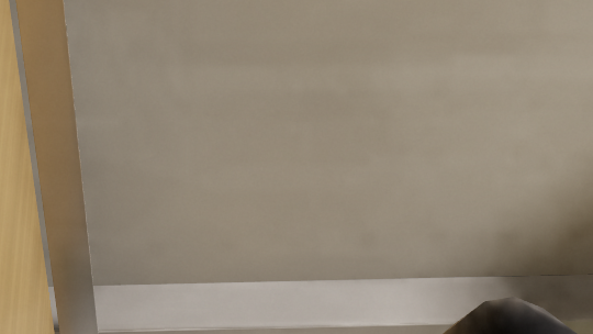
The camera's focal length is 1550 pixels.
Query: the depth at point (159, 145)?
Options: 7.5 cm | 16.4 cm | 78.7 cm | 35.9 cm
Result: 78.7 cm
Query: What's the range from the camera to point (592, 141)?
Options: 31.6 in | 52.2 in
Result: 31.6 in
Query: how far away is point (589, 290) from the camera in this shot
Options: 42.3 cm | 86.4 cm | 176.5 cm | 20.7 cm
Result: 86.4 cm
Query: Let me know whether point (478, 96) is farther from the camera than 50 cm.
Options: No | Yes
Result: Yes
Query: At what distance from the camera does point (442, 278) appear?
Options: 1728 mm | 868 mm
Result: 868 mm
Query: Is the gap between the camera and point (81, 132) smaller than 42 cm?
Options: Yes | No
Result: No
